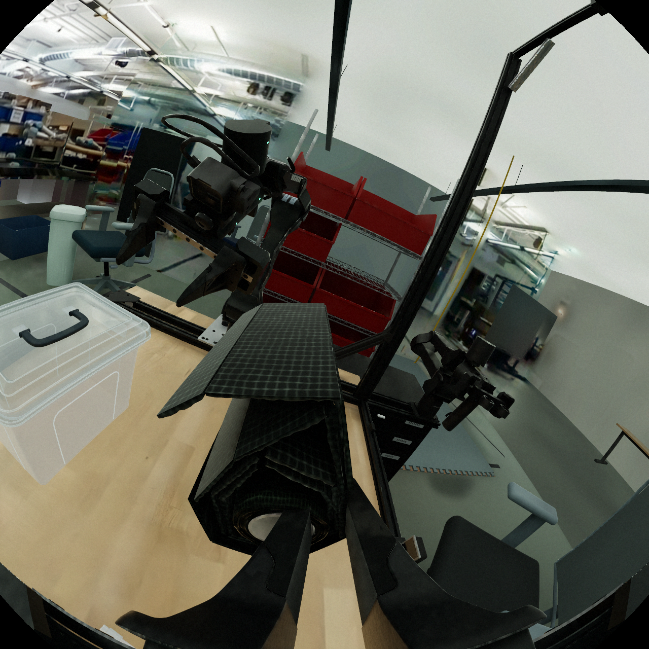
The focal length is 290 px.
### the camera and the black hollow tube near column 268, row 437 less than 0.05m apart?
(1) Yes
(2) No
2

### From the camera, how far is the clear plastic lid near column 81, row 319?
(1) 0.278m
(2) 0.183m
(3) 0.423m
1

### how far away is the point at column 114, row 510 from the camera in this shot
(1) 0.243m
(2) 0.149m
1

